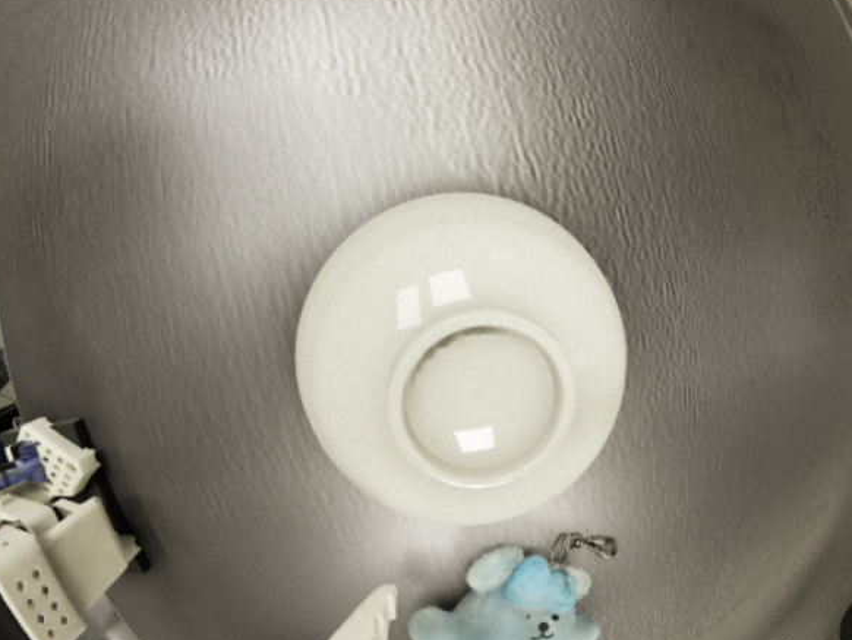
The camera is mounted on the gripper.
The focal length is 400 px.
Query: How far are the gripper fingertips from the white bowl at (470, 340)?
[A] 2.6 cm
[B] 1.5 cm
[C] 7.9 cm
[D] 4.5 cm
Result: C
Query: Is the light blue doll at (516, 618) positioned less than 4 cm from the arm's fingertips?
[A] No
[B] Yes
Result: A
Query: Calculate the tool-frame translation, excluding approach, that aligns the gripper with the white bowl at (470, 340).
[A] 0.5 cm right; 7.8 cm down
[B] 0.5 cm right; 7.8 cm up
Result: B
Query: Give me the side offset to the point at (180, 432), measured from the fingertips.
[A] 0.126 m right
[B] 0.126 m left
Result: B
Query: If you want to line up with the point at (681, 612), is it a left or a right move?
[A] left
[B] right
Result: B
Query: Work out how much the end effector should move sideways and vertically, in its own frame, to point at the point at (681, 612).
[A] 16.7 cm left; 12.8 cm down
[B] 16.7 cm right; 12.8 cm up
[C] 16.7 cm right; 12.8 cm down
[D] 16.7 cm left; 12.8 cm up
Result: C
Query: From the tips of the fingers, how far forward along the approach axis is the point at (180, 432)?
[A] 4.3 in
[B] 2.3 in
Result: B
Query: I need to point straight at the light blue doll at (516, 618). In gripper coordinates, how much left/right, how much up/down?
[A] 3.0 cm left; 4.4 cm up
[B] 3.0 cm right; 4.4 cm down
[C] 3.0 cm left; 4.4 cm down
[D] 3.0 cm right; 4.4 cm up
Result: B
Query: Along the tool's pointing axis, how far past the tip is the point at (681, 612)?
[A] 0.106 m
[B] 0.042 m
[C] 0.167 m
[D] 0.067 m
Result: D
